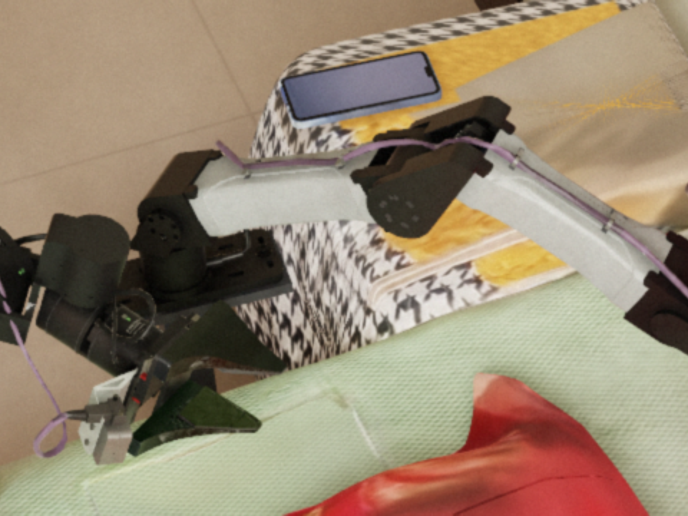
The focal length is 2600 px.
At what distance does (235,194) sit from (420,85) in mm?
408

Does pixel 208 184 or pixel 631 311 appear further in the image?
pixel 208 184

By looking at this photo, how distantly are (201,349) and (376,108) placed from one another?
1.758 ft

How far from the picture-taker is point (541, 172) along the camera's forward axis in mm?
2203

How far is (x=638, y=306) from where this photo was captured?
221.1 centimetres

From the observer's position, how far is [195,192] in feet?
7.741

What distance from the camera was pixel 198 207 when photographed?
2.367 m

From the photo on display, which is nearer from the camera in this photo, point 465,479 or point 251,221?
point 465,479

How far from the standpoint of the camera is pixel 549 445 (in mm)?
2230

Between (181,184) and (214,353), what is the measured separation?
21.7 cm

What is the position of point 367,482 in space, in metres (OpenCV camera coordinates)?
(0.020, 0.193, 2.229)

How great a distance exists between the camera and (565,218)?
2.192 metres

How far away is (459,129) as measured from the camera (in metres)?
2.256

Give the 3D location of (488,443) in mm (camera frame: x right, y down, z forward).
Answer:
(129, 166, 2322)

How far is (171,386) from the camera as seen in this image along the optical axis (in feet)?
7.501

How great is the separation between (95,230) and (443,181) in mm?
301
